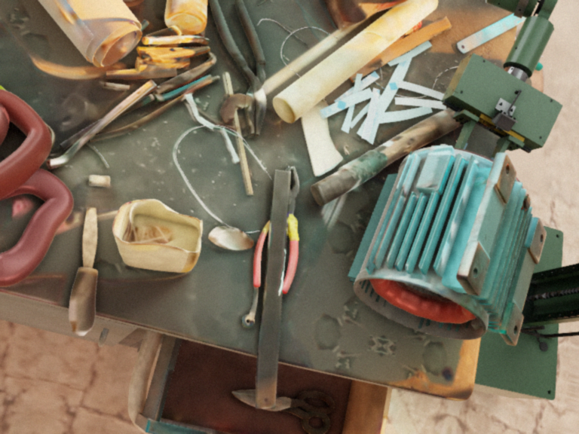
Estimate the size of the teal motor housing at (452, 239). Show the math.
Physical size ~ 23.8 cm
Edges: (370, 217), (538, 262)
Size in pixels = sqrt((538 - 370)**2 + (262 - 217)**2) = 174 px
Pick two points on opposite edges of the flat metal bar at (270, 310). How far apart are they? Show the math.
Physical size ~ 32.6 cm
Edges: (264, 408), (280, 170)
Size in pixels = sqrt((280 - 264)**2 + (408 - 170)**2) = 239 px
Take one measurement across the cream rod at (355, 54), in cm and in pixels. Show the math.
Physical size ~ 4.3 cm
Edges: (346, 42), (364, 65)
Size in pixels = sqrt((364 - 346)**2 + (65 - 42)**2) = 29 px
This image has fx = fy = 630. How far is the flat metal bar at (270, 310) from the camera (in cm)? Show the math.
Depth = focal length * physical size / size in pixels = 630 * 32.6 / 239 = 85.9 cm
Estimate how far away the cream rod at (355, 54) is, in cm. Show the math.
Depth = focal length * physical size / size in pixels = 630 * 4.3 / 29 = 93.4 cm
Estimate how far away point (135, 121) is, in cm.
86.9
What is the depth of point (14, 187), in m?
0.767
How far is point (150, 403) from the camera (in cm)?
94.9
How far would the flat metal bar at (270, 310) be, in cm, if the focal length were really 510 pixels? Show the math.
Depth = focal length * physical size / size in pixels = 510 * 32.6 / 239 = 69.6 cm
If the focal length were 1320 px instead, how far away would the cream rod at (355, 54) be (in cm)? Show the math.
Depth = focal length * physical size / size in pixels = 1320 * 4.3 / 29 = 195.7 cm
